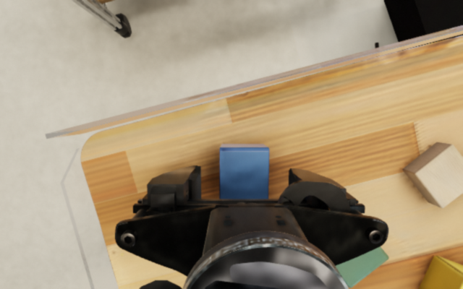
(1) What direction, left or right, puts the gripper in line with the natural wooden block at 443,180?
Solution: Right
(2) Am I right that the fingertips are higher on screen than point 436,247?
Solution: Yes
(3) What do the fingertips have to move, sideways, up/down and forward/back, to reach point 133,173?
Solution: Left by 75 mm, up by 1 mm, forward by 27 mm
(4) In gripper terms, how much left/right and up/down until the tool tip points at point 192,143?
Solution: Left by 34 mm, up by 21 mm
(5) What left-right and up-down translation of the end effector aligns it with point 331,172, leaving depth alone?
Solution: Right by 60 mm, up by 2 mm
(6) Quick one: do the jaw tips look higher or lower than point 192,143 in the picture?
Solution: Lower
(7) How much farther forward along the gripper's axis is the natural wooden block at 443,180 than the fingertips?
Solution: 12 mm
